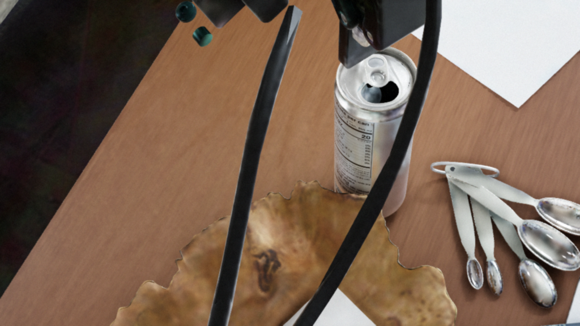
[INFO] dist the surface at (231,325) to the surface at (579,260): 26.2 centimetres
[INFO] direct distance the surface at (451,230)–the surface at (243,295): 17.4 centimetres
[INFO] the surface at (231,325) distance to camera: 65.3 centimetres
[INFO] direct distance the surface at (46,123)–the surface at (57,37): 15.4 centimetres
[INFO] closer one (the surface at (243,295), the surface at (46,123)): the surface at (243,295)
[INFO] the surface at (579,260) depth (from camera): 67.5 centimetres
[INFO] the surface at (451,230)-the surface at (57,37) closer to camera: the surface at (451,230)
